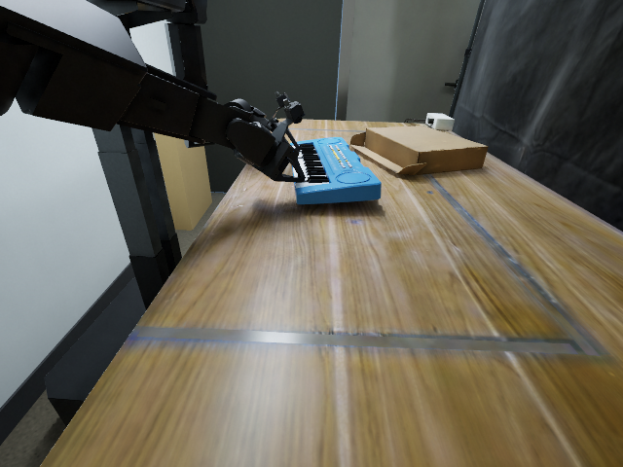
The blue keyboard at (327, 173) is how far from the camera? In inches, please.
roughly 25.5 inches
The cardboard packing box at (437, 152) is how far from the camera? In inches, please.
roughly 30.6 inches
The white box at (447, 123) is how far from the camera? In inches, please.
roughly 49.6 inches
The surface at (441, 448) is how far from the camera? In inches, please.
roughly 9.5 inches
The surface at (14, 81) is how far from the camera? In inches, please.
roughly 10.6 inches
